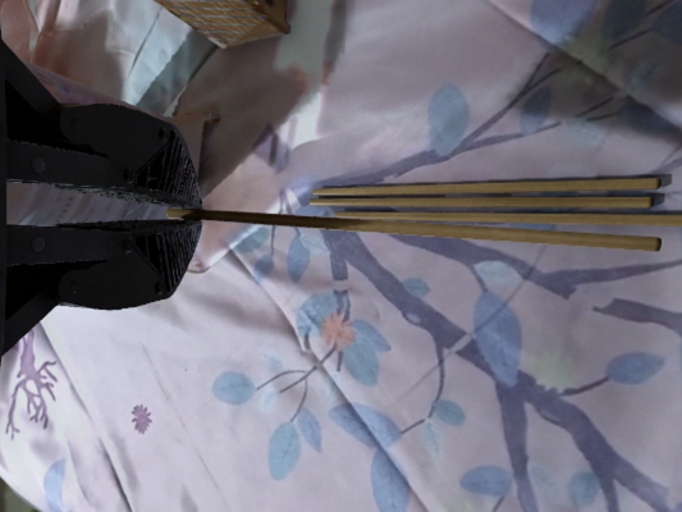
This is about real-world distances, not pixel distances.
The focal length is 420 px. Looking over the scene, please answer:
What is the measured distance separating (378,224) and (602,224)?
0.468 ft

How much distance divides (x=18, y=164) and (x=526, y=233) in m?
0.170

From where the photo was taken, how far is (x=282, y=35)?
33.8cm

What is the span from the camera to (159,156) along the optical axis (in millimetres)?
144

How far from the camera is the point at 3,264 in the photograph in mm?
70

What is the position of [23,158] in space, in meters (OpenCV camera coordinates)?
(-0.068, -0.021, 0.088)

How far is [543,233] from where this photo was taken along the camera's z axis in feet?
0.577

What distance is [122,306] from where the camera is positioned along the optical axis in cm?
12.6

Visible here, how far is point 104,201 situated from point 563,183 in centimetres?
30.9

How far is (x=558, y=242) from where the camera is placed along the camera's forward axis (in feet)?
0.576

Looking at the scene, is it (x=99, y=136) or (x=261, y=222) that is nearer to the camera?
(x=99, y=136)

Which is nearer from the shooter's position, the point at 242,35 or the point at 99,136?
the point at 99,136

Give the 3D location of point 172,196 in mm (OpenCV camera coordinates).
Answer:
(-61, -22, 151)

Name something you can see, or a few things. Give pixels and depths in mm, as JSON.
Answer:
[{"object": "thin chopstick", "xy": [297, 222], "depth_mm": 187}]

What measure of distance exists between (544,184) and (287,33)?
226mm

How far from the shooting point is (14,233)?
0.087 meters

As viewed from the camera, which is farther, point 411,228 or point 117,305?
point 411,228

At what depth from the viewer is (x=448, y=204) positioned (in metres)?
0.276
